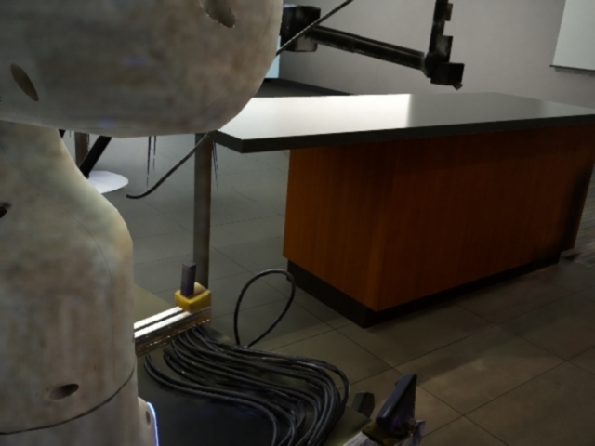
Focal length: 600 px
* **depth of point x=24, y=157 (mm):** 298
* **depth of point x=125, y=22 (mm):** 190
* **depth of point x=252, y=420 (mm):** 532
